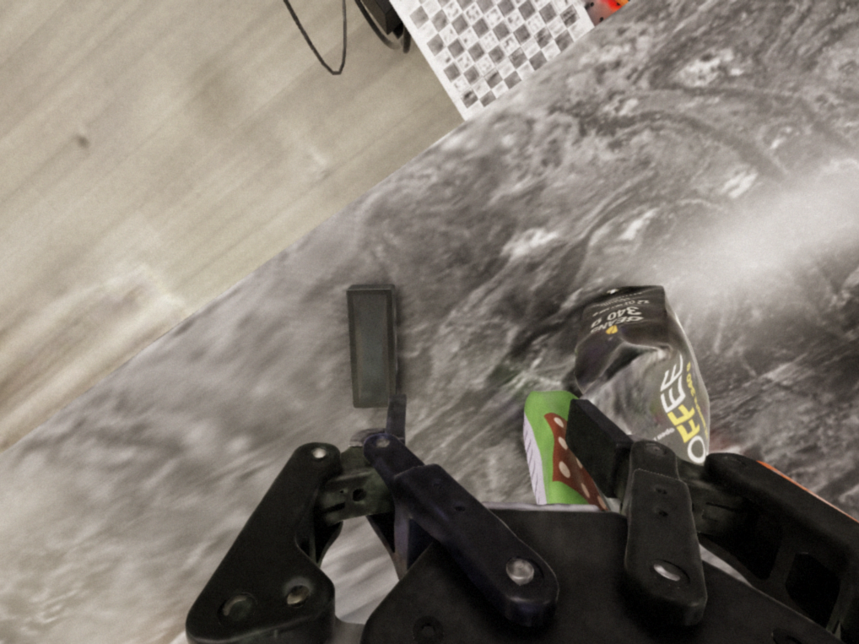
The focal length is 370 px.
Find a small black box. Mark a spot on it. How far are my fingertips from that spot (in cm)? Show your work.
Where the fingertips would meet: pixel (483, 409), depth ≈ 16.8 cm
Small black box: pixel (380, 327), depth ≈ 34.9 cm
Ahead = object depth − fingertip depth = 34.9 − 16.8 = 18.1 cm
Right of the fingertips ≈ -5.7 cm
Down from the fingertips ≈ -4.2 cm
Total distance = √(ahead² + right² + down²) = √(18.1² + (-5.7)² + (-4.2)²) = 19.4 cm
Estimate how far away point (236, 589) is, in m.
0.07
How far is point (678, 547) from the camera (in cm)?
7.2
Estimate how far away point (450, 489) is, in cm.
8.7
